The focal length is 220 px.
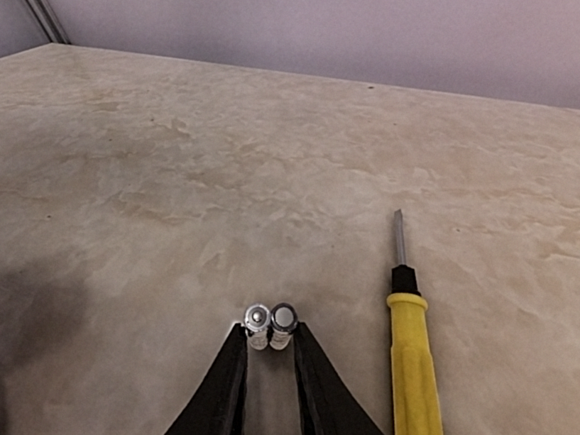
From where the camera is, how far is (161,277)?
131 millimetres

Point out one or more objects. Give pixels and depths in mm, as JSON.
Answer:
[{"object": "yellow screwdriver", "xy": [414, 406], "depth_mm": 95}, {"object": "battery", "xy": [260, 318], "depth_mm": 78}]

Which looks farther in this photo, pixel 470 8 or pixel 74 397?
pixel 470 8

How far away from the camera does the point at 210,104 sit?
276mm

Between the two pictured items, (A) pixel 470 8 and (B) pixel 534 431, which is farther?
(A) pixel 470 8

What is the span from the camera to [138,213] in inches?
6.28

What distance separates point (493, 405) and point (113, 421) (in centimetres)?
17.2

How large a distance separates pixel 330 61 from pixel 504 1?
0.213 meters

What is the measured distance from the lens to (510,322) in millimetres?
138

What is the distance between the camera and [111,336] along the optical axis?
0.356 feet

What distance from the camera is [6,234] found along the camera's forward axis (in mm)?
137

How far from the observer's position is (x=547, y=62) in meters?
0.336

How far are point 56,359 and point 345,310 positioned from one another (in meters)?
0.154

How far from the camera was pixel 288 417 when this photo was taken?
9.9cm

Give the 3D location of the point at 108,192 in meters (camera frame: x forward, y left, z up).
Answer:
(0.170, 0.156, 0.021)

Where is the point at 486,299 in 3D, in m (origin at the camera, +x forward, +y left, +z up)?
(0.145, -0.114, -0.049)

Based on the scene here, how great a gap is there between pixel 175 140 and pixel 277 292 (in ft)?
0.636

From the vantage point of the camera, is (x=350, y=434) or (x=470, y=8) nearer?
(x=350, y=434)
